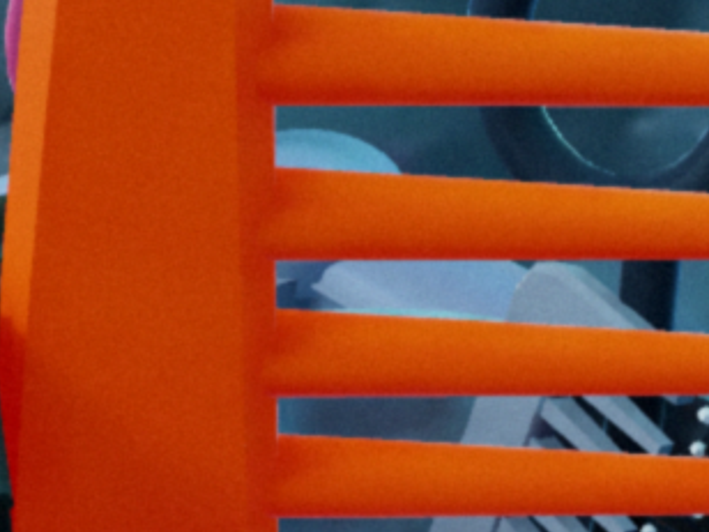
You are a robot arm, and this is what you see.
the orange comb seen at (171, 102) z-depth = 53 millimetres.
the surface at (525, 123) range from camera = 139 millimetres.
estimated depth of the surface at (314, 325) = 62 millimetres.
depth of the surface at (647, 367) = 62 millimetres.
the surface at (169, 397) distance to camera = 61 millimetres.
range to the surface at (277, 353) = 61 millimetres.
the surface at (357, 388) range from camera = 62 millimetres.
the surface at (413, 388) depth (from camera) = 62 millimetres.
